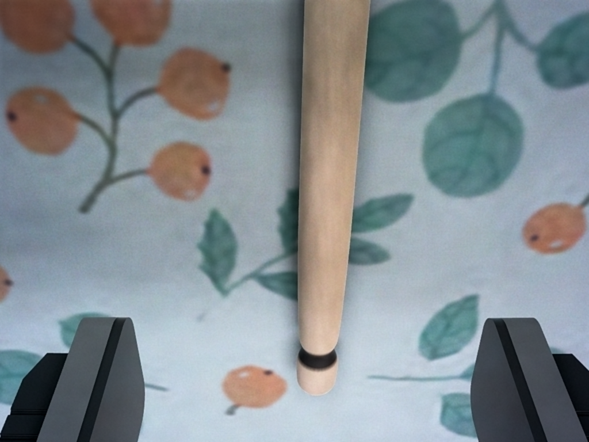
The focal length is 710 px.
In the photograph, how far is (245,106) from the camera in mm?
205

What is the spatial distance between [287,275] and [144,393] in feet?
0.42

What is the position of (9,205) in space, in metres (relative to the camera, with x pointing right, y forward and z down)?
(-0.090, 0.224, -0.005)

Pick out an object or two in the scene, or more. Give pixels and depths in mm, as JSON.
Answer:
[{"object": "wooden dowel", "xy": [329, 194], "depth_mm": 204}]

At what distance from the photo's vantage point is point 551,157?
21.8 centimetres

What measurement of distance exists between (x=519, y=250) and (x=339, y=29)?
108 millimetres

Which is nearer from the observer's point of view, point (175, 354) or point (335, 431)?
point (175, 354)

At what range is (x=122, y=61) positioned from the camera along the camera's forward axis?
19.6cm

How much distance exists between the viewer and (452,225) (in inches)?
9.16

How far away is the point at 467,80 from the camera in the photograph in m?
0.20

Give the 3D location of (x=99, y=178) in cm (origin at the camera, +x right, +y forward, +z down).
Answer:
(-6.0, 21.8, -1.3)

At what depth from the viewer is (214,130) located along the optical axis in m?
0.21

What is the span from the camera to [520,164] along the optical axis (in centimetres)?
21.9

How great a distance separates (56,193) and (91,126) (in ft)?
0.09

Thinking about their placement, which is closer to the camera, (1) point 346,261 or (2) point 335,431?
(1) point 346,261

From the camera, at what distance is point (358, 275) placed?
0.803 ft

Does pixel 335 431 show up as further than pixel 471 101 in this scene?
Yes

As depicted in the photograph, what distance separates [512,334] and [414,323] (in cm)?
15.8
